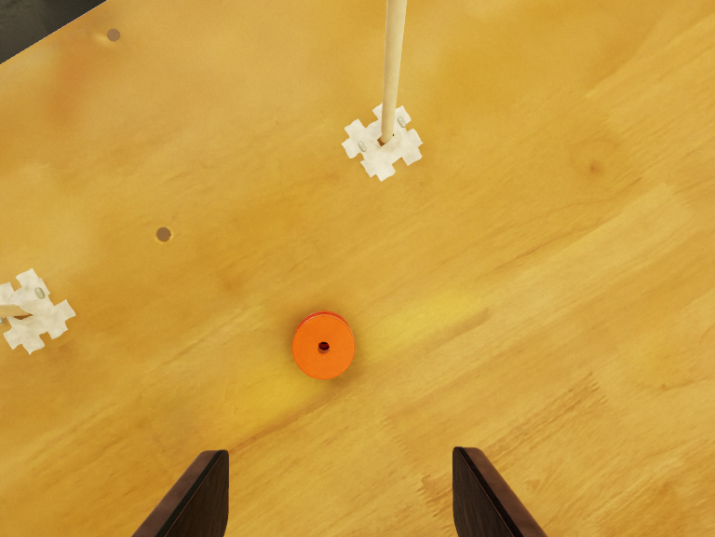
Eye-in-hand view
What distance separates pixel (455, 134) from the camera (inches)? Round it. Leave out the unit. 8
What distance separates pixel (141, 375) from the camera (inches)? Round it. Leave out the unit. 7
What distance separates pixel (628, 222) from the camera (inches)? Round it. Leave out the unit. 8
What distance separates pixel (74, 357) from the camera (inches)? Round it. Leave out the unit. 7
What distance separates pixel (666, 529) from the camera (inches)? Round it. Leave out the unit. 8
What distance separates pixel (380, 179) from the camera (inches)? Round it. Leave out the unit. 8
